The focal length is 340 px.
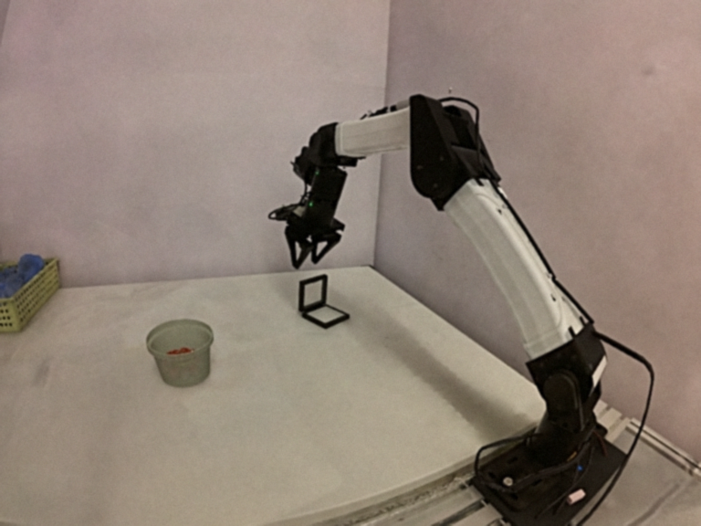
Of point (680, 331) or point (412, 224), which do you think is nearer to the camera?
point (680, 331)

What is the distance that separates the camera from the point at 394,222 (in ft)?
3.12

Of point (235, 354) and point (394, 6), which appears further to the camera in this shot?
point (394, 6)

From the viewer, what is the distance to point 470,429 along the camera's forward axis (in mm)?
386

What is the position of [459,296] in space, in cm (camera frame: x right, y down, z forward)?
(24.5, 7.5, 72.9)

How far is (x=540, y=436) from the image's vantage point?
0.29 metres

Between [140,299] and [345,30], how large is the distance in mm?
897

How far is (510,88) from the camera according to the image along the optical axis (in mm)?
527

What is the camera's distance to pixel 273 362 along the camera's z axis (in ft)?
1.69

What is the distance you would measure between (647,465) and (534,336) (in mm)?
279

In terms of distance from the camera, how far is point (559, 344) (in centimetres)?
27.0

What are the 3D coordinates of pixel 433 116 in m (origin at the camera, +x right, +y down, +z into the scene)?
(0.091, -0.161, 0.339)

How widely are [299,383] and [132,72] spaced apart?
820 mm

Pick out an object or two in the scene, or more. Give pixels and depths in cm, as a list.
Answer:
- plastic tub (160, 337): 45.5 cm
- green basket (52, 268): 63.4 cm
- black hinged case (313, 314): 67.0 cm

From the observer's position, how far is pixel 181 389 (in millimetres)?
420

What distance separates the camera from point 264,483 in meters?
0.29

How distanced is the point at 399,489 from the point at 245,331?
0.41 m

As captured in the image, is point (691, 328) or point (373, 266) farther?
point (373, 266)
